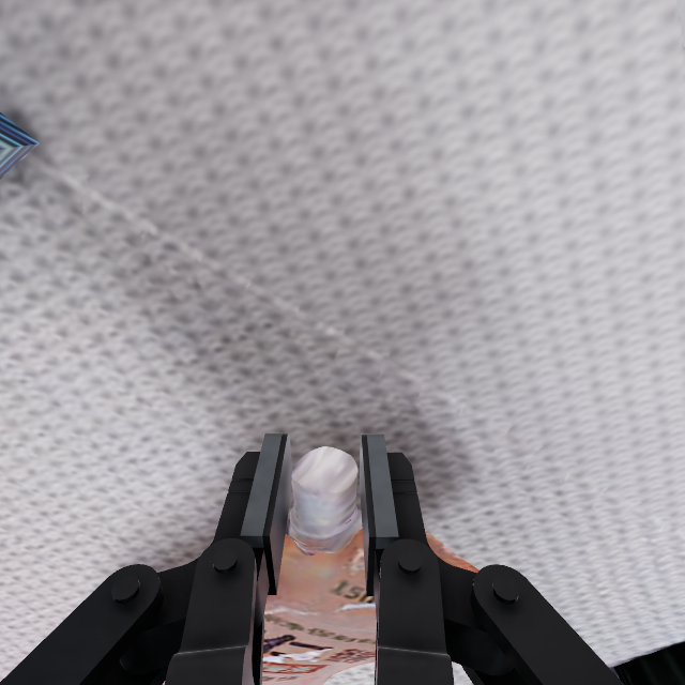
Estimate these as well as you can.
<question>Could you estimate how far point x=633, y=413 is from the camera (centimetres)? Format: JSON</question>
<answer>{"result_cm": 19.4}</answer>
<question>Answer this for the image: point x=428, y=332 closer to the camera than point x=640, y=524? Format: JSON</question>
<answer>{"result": true}</answer>
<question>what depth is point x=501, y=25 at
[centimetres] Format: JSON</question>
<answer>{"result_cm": 12.8}</answer>
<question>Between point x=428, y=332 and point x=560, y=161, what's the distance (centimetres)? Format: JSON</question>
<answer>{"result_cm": 7.1}</answer>
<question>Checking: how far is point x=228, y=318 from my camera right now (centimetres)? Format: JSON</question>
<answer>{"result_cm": 17.1}</answer>
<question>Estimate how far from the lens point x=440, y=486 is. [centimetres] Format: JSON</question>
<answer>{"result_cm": 21.3}</answer>
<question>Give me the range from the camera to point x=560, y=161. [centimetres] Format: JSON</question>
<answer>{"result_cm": 14.5}</answer>
